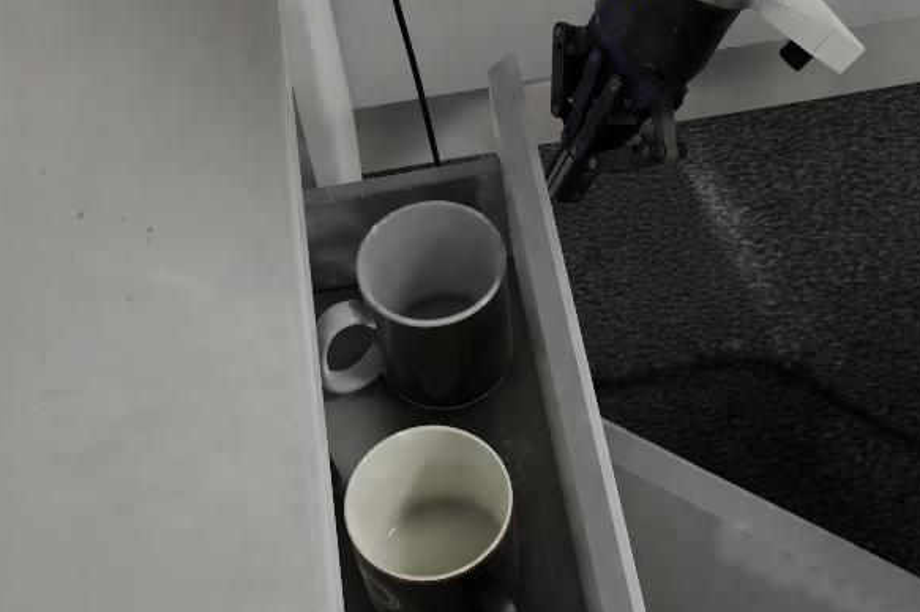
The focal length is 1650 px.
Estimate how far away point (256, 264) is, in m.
0.858
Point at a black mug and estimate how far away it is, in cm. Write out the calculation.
Pixel: (445, 576)
Edges: (356, 560), (517, 538)
Apparent size = sqrt((517 - 356)**2 + (560 - 538)**2) = 162 px
Real size ~ 8.7 cm
Depth = focal length * real size / apparent size = 1650 * 8.7 / 162 = 88.6 cm
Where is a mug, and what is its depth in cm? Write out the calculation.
Pixel: (426, 291)
Edges: (414, 203), (414, 403)
Apparent size = 403 - 203 = 200 px
Real size ~ 12.5 cm
Depth = focal length * real size / apparent size = 1650 * 12.5 / 200 = 103.1 cm
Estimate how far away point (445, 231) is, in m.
1.012
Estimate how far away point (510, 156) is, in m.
0.986
